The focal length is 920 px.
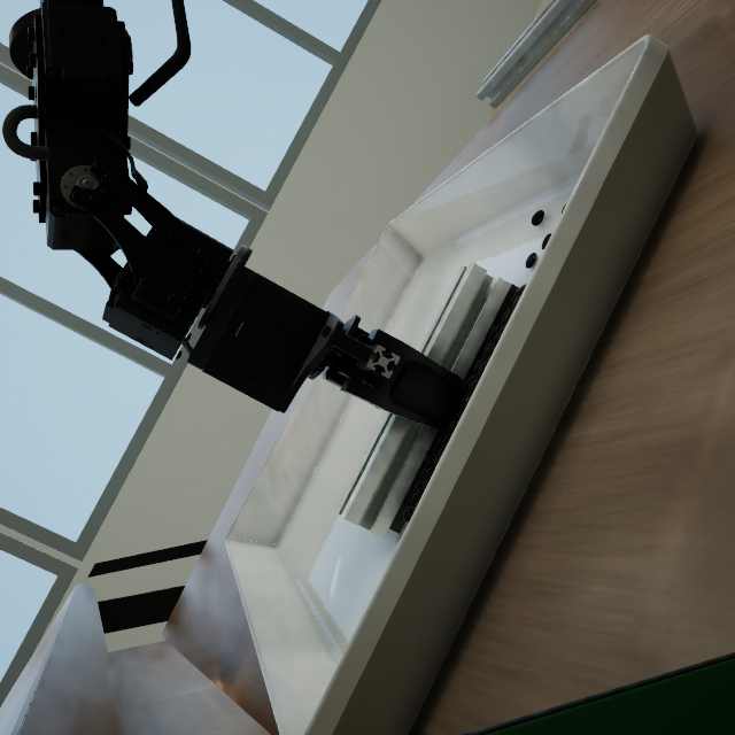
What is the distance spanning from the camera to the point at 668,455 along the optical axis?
9.01 inches

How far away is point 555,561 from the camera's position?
25.7cm

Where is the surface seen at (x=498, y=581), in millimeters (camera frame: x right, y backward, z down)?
(41, -284, 66)

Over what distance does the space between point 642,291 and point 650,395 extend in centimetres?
5.1

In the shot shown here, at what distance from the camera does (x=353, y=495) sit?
0.388 m

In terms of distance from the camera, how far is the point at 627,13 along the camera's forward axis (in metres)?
0.478

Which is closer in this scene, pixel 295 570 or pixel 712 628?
pixel 712 628

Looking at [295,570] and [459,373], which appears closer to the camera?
[459,373]

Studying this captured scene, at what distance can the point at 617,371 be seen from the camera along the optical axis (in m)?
0.280

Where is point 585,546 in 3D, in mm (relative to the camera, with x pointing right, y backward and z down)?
(58, -245, 48)

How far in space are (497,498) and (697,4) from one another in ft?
0.767

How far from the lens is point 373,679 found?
27.4 centimetres

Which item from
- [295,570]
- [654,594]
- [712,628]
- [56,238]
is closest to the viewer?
[712,628]

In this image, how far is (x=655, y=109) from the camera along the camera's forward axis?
0.967ft

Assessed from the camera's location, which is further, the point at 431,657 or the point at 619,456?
the point at 431,657

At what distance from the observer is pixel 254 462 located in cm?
100.5

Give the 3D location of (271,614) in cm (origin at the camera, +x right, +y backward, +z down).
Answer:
(-4.6, -43.9, 11.8)

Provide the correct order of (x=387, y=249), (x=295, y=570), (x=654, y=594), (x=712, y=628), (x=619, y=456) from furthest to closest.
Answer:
(x=387, y=249)
(x=295, y=570)
(x=619, y=456)
(x=654, y=594)
(x=712, y=628)

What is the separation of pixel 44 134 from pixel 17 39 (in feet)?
0.160

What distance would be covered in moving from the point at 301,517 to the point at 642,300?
0.360m

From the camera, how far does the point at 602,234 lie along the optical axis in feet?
0.959

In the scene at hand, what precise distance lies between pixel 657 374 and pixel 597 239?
0.057 metres

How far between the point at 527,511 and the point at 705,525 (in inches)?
3.63
